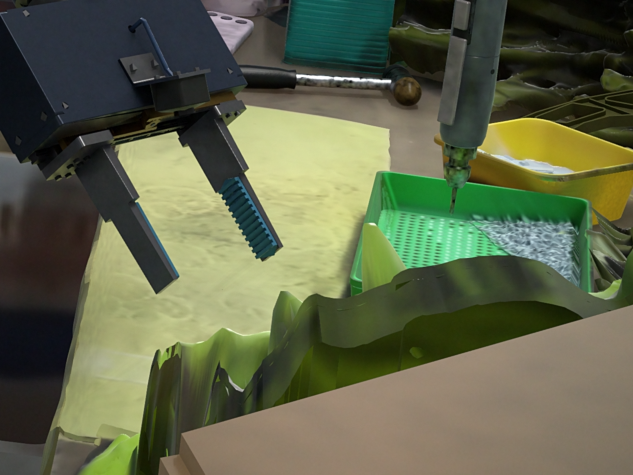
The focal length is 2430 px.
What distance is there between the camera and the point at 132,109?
1357 mm

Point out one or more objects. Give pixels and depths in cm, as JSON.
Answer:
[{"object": "grey electric screwdriver", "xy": [467, 47], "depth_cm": 152.1}]

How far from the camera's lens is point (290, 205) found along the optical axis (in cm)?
173.6

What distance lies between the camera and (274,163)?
6.003 ft

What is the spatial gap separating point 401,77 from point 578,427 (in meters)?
1.379

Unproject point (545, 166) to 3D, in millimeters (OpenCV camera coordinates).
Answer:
(174, -54, 1844)

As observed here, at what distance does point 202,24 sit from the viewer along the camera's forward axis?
4.708 feet

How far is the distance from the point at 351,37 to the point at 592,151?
360 millimetres

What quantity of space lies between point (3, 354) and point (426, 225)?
3.811ft

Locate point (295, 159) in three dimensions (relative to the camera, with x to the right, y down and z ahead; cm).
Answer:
(-1.6, -5.9, 184.6)

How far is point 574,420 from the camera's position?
0.680 metres

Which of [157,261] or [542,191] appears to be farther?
[542,191]

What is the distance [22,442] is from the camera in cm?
280.4

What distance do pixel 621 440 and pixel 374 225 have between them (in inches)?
11.20

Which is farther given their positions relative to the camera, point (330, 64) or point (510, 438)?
point (330, 64)

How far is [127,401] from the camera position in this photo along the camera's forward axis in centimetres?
136.1

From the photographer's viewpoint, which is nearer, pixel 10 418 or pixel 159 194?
pixel 159 194

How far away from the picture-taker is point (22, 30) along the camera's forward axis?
4.368 ft
